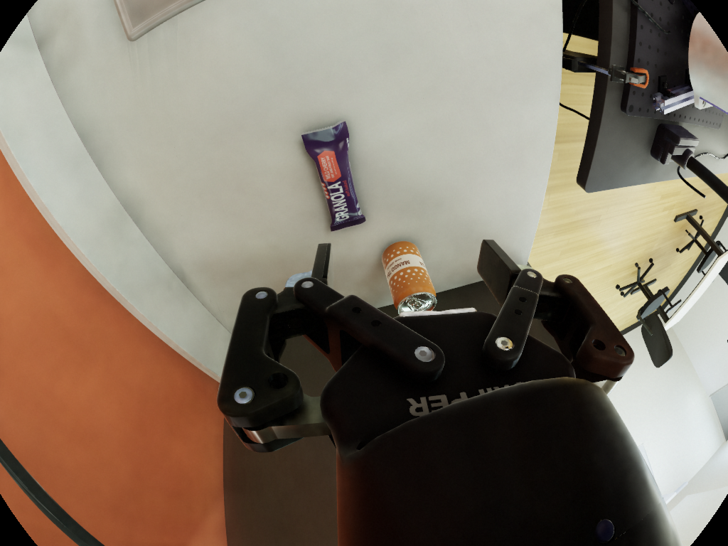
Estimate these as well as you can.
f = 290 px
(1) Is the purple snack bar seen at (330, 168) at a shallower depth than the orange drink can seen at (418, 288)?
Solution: yes
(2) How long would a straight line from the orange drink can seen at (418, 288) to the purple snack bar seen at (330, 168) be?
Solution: about 17.7cm
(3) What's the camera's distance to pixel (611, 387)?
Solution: about 7.6cm
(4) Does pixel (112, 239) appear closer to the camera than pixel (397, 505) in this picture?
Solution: no
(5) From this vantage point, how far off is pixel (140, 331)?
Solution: about 31.0cm
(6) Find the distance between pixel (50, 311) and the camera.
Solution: about 17.2cm
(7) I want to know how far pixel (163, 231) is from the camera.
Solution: about 34.0cm
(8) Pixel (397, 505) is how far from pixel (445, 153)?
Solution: about 36.0cm
